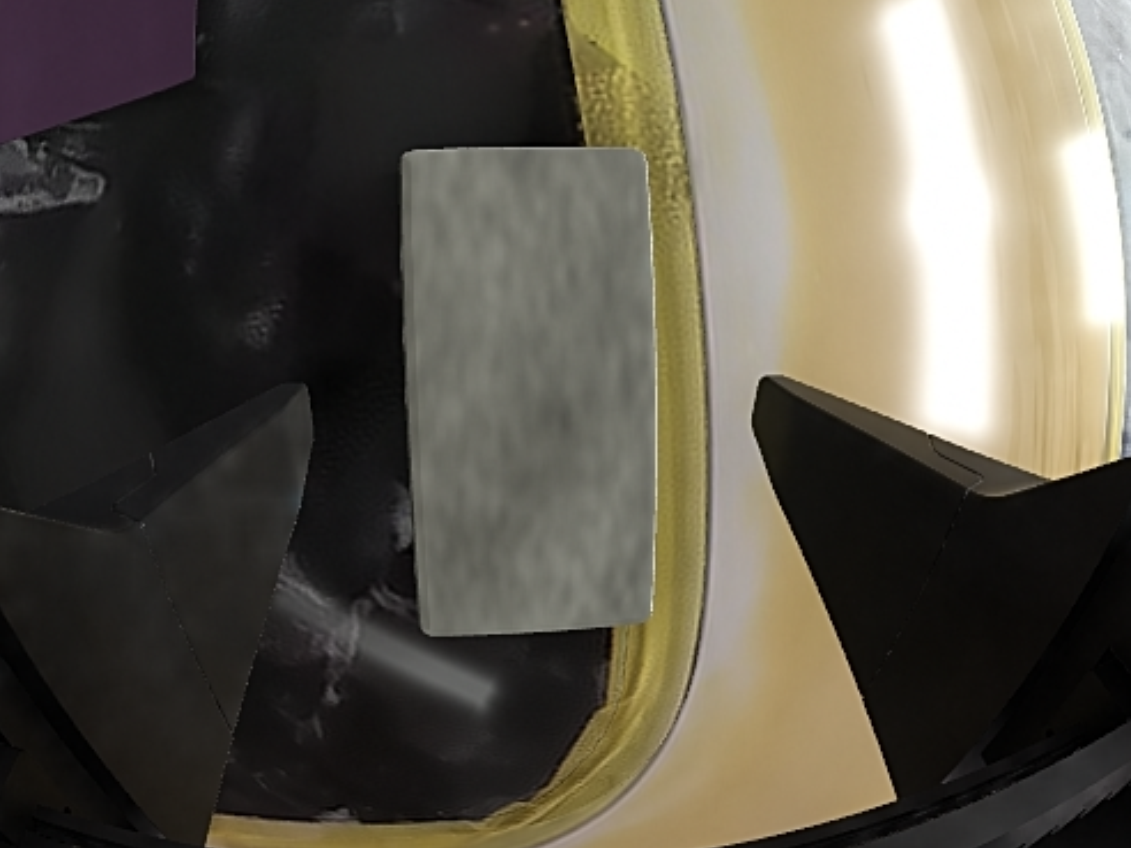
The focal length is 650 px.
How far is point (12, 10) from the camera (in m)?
0.138
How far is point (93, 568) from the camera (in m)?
0.048
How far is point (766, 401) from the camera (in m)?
0.104
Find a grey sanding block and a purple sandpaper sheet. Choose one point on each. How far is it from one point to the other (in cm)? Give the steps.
Grey sanding block: pixel (481, 293), depth ≈ 12.7 cm
Purple sandpaper sheet: pixel (109, 24), depth ≈ 13.8 cm
Offset in the image plane ≈ 12.8 cm
Depth offset = 13.8 - 12.7 = 1.1 cm
Distance = √(offset in the image plane² + depth offset²) = √(12.8² + 1.1²) = 12.8 cm
